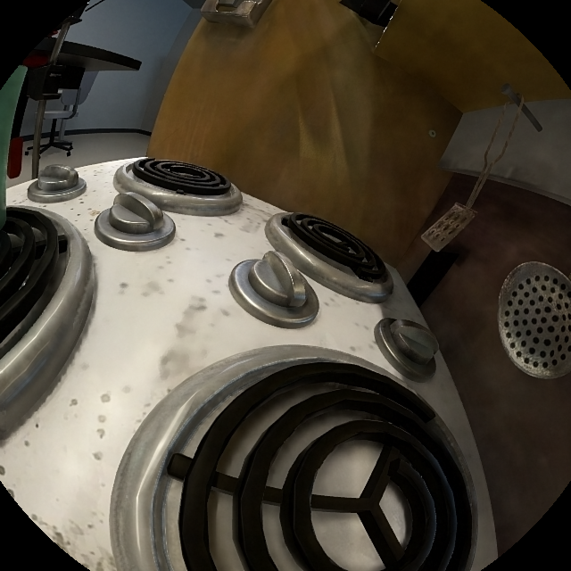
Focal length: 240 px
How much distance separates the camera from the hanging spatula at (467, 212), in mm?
117 millimeters

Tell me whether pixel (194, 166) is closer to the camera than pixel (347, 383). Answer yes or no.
no

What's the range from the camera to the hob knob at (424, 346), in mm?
132 millimeters

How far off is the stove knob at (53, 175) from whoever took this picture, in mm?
103 millimeters

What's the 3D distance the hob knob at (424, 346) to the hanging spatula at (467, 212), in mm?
92 millimeters

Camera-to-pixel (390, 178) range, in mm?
245 millimeters

